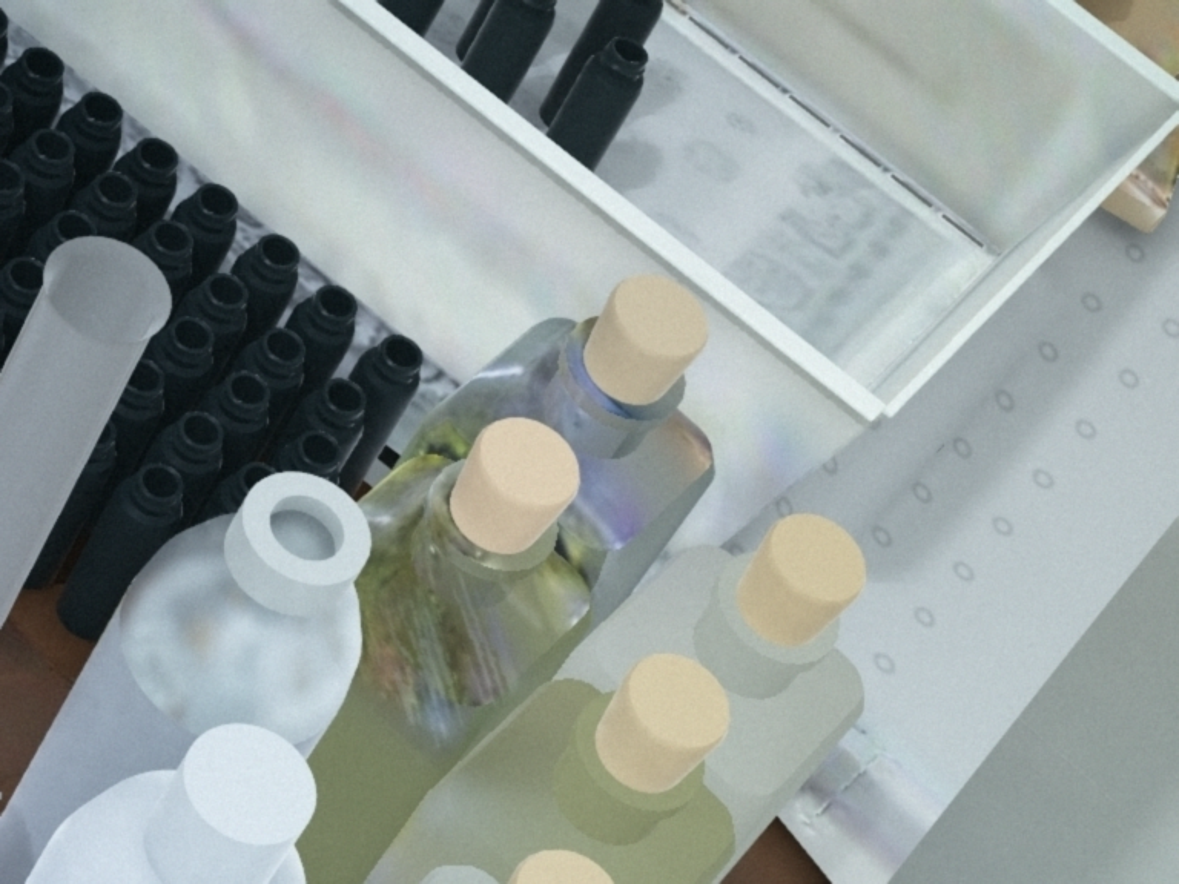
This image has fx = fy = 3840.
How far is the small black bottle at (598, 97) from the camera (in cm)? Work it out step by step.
Actual size ≈ 1.9 cm
Edges: (574, 83), (628, 115)
Size in pixels = √((628 − 574)² + (115 − 83)²) = 63 px
Depth = focal length × actual size ÷ size in pixels = 3840 × 1.9 ÷ 63 = 115.8 cm
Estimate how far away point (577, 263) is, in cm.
107.2
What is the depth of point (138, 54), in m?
1.12
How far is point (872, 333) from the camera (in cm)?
120.6
